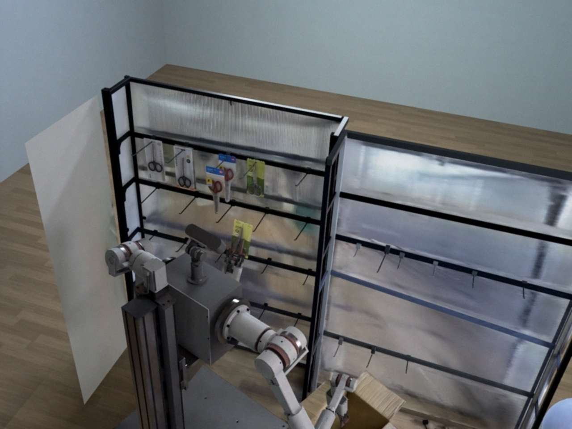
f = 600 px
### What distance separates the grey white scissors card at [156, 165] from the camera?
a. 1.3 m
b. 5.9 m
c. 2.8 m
c

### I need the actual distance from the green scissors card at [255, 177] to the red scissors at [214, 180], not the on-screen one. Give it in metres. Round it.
0.2 m.

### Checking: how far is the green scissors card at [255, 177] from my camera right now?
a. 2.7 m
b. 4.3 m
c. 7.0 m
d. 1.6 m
a

